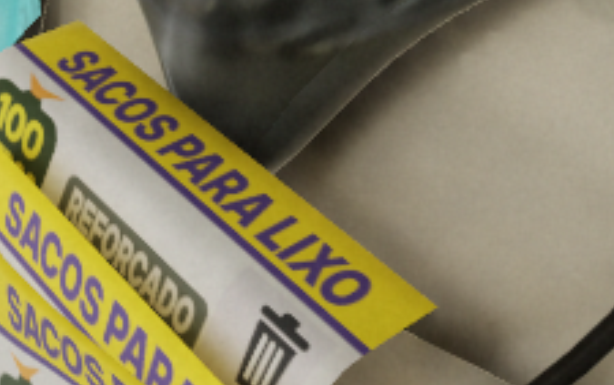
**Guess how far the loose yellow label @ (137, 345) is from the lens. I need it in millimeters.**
238 millimeters

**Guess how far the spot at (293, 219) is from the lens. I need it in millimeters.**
240 millimeters

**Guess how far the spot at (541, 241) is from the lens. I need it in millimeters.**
244 millimeters

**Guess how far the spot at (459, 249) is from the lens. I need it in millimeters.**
261 millimeters

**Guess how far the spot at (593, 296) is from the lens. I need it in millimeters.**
236 millimeters

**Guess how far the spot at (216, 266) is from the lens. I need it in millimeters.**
231 millimeters

